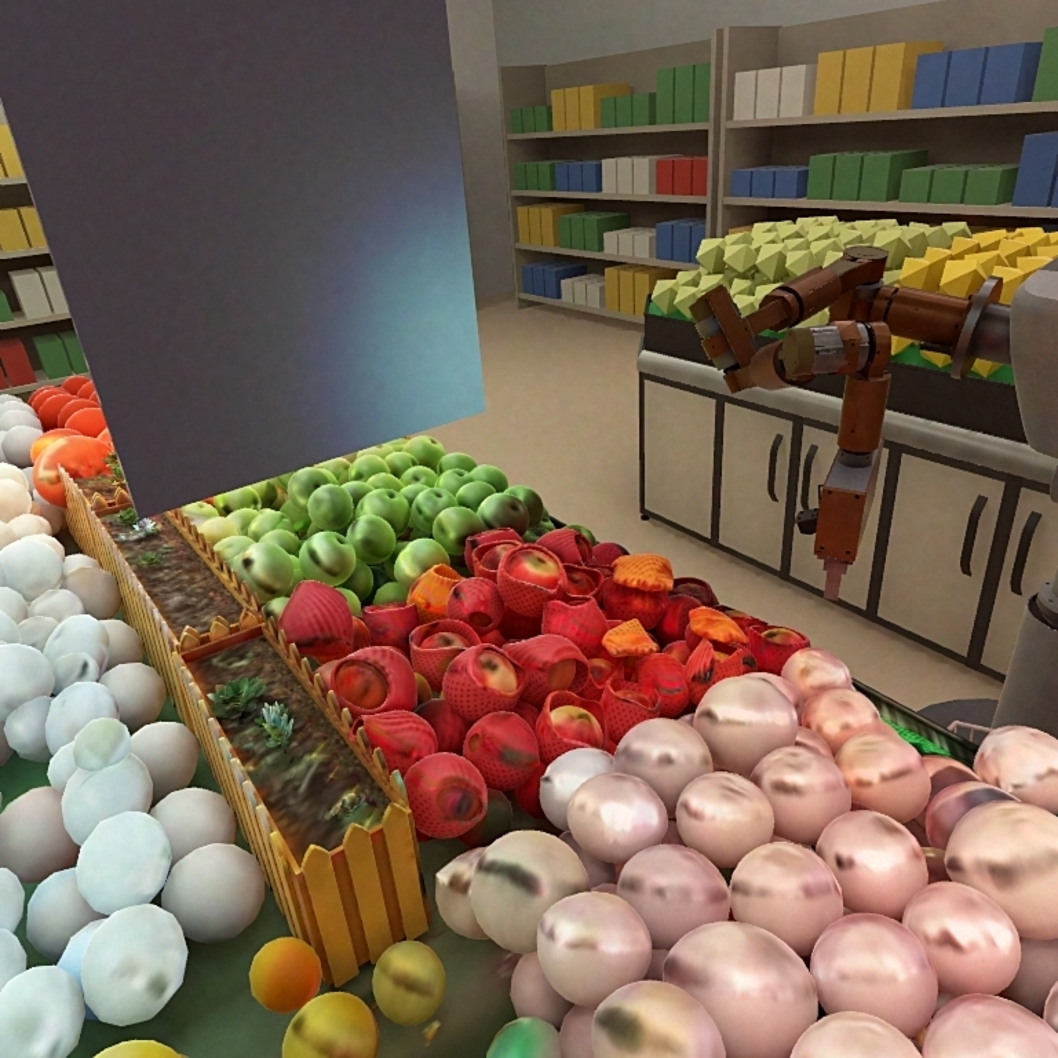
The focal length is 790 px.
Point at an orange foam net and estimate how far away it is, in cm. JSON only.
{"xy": [648, 576], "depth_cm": 104.1}
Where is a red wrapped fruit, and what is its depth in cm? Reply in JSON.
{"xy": [325, 617], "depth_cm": 91.7}
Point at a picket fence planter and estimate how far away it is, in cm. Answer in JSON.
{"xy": [307, 814], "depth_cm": 70.3}
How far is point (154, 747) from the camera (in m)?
0.88
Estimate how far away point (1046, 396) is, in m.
1.20
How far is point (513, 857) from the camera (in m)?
0.65
